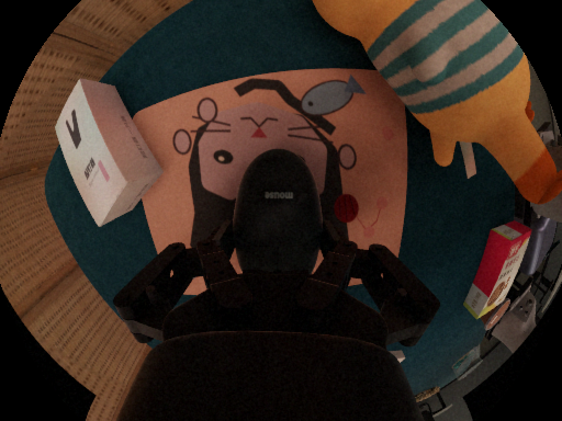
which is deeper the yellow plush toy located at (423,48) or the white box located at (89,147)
The white box.

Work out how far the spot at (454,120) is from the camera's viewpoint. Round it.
3 in, roughly.

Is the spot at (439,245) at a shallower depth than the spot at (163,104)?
No.

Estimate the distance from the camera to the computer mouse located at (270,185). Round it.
5 in or so.

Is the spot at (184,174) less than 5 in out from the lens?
No.

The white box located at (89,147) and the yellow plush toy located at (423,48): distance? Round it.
I get 9 in.

